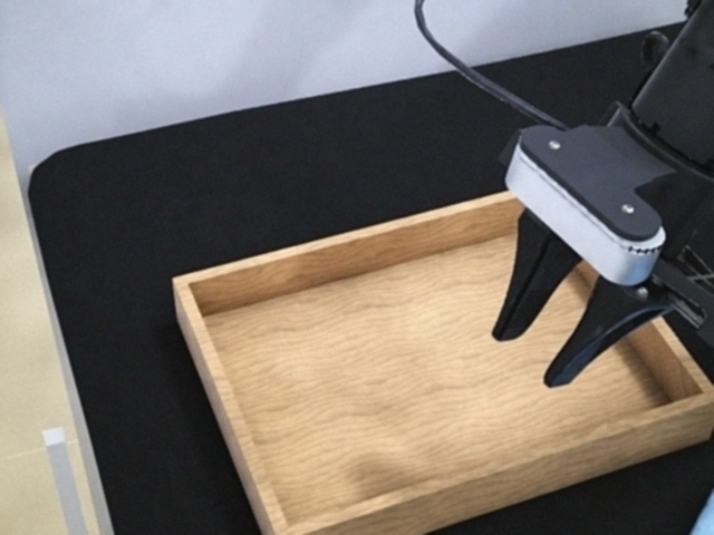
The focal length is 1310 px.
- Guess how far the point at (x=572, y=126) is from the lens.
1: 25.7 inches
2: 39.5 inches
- 2: 39.5 inches
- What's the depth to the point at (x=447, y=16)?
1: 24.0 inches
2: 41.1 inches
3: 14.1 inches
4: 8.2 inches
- 2: 41.1 inches
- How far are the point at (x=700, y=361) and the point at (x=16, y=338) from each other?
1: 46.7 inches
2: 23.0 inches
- 1: 46.7 inches
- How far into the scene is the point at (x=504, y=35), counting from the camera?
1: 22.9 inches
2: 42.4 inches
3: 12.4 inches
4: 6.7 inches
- 2: 42.4 inches
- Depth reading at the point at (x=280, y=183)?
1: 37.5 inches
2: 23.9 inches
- 1: 37.5 inches
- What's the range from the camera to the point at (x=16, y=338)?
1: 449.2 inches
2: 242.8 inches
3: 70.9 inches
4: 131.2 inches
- 3: 70.9 inches
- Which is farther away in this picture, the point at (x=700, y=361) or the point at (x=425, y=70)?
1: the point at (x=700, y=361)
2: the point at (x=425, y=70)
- 2: the point at (x=425, y=70)
